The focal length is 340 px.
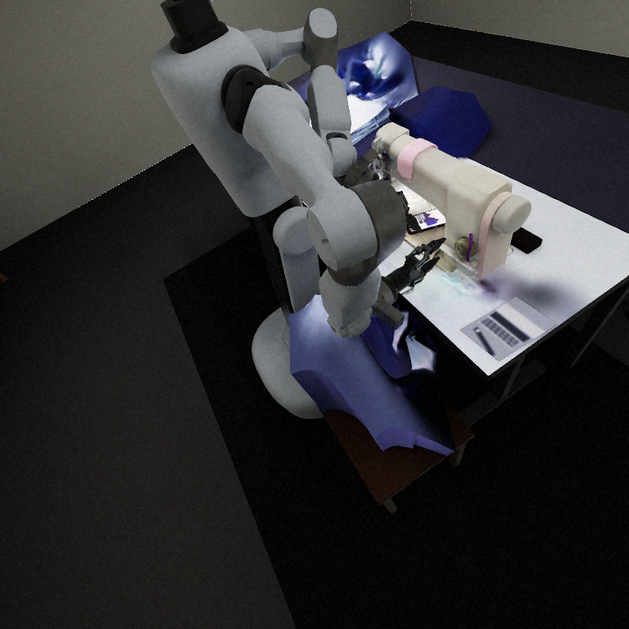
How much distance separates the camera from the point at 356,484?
140.2cm

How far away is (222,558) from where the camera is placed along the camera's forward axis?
1383 mm

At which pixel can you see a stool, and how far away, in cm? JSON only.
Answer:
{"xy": [366, 454], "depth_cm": 106.6}

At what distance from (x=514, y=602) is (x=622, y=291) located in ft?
3.34

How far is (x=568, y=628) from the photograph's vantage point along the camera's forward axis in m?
1.03

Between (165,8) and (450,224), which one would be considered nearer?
(165,8)

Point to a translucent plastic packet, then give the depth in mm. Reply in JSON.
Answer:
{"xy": [461, 280], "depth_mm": 935}

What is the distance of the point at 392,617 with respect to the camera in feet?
3.77

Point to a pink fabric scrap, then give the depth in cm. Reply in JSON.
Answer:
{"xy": [408, 151], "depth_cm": 89.6}

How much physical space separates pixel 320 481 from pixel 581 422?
104.1cm

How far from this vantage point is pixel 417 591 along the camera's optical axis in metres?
1.17

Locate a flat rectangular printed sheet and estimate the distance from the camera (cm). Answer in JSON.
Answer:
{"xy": [506, 335], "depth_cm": 81.6}

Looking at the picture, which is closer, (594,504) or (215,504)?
(594,504)

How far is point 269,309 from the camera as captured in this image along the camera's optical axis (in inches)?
80.89

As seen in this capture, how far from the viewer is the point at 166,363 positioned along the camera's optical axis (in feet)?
6.69

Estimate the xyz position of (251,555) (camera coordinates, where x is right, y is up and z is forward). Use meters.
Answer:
(-0.251, -0.953, 1.362)

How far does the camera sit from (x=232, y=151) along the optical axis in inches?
29.49

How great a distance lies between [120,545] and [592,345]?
2.22 m

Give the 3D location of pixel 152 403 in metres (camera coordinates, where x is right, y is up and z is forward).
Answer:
(-0.893, -0.490, 1.903)

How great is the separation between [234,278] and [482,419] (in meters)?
1.65
